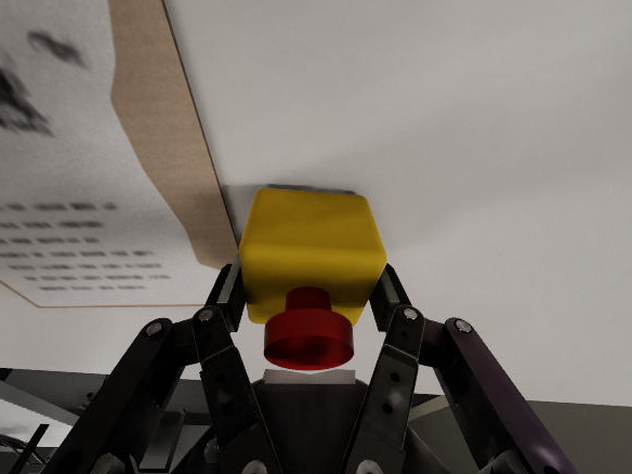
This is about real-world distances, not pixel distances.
The segment joining pixel (124, 172) and pixel (626, 373) has a length of 744 millimeters.
The estimated distance from the stop button box near (295, 287) to pixel (613, 337) is 444 millimeters.
In terms of distance to the camera, between the stop button box near (295, 287) and pixel (613, 337) the larger belongs to pixel (613, 337).
Pixel (178, 258) sits 180 millimeters from the camera.
Looking at pixel (626, 373) and pixel (124, 172), the one further back is pixel (626, 373).
The distance from the camera to pixel (255, 5) is 86 millimeters.
